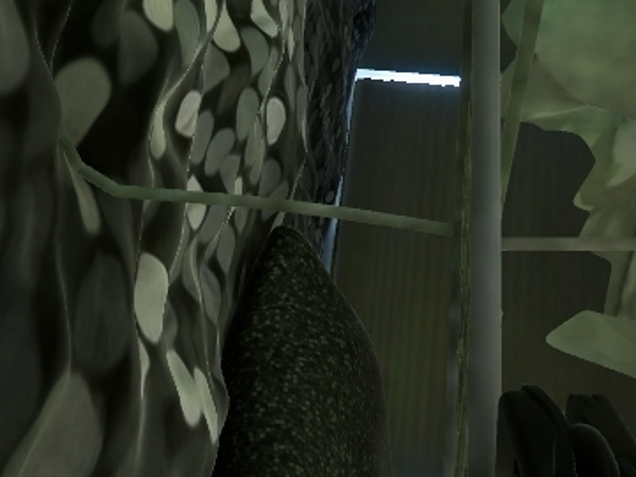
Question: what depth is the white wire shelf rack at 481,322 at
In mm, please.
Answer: around 188 mm

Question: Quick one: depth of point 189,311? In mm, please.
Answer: around 726 mm

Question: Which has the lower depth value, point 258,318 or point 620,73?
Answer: point 620,73

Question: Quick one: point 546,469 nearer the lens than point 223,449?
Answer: yes

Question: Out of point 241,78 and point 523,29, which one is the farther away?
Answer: point 241,78

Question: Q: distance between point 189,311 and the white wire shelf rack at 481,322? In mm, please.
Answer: around 552 mm

